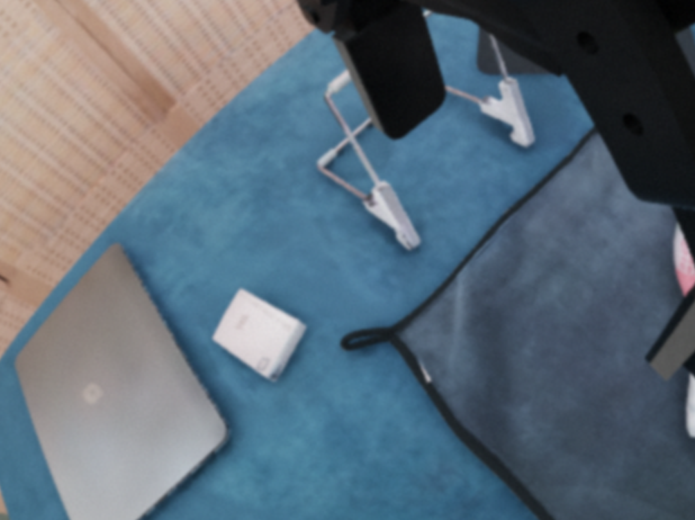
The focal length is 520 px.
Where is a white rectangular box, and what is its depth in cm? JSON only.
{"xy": [245, 333], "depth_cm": 44.9}
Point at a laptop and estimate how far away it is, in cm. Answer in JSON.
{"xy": [105, 335], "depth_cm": 52.4}
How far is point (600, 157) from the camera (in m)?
0.397
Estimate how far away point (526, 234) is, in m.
0.400
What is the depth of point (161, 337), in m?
0.492
